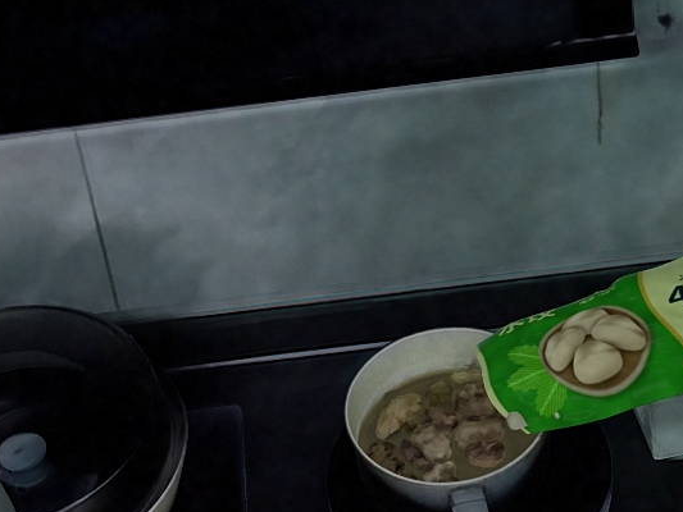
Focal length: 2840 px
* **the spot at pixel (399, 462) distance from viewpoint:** 8.5 ft
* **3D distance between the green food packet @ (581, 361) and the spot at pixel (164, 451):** 1.3 ft
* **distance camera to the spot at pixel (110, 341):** 8.7 ft
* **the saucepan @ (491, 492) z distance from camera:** 8.3 ft
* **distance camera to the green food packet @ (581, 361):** 8.1 ft
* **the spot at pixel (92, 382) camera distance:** 8.8 ft
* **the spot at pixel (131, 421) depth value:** 8.7 ft
